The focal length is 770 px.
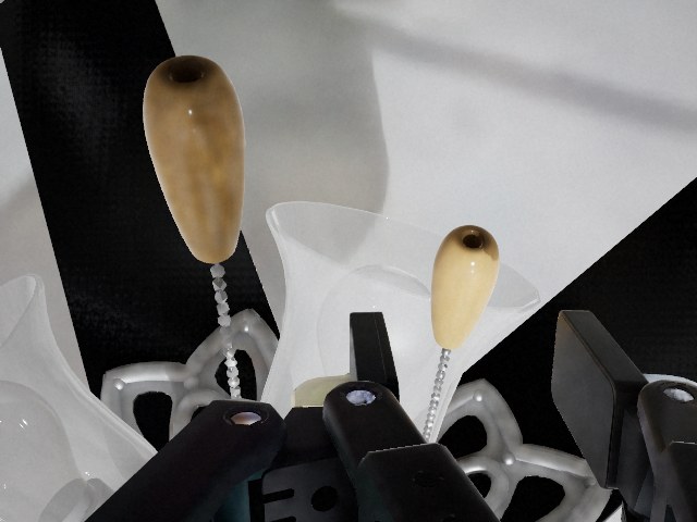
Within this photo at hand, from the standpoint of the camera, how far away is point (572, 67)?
3.817 feet

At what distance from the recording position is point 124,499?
96mm

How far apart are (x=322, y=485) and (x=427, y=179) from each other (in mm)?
894

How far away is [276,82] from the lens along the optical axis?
111.7 centimetres

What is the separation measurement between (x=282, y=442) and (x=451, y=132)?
0.975 meters

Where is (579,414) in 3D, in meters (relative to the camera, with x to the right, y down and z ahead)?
(0.046, 0.031, 0.153)

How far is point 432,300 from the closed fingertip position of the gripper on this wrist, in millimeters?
30

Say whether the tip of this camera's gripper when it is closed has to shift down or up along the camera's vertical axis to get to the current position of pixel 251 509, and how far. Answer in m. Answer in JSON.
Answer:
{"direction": "down", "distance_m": 0.018}

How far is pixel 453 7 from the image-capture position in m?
1.262

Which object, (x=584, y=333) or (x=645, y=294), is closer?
(x=584, y=333)

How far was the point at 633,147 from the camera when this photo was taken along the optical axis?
3.443 ft

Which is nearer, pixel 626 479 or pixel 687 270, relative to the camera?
pixel 626 479

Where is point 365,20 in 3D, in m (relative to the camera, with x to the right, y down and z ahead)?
(0.027, -0.387, 1.229)

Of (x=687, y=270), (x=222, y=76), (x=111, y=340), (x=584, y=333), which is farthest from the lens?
(x=687, y=270)

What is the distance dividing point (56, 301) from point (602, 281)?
590mm

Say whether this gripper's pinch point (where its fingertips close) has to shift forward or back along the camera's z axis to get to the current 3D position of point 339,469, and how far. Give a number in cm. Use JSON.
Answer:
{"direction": "back", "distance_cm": 5.3}

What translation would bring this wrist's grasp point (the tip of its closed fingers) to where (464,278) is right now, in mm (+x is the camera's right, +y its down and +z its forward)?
(2, -16, 13)

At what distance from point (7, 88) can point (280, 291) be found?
1.775 ft

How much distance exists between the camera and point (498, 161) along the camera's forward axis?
1.022 metres

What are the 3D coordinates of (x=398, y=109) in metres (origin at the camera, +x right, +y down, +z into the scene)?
(0.070, -0.215, 1.086)

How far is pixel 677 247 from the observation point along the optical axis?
559 millimetres

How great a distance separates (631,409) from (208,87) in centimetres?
8.8

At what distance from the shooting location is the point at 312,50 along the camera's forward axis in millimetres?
1171

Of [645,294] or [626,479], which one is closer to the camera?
[626,479]

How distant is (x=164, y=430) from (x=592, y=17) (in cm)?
106.7

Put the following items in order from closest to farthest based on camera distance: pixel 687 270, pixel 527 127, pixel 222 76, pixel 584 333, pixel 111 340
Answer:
1. pixel 222 76
2. pixel 584 333
3. pixel 111 340
4. pixel 687 270
5. pixel 527 127

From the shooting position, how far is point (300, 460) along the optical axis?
116 mm
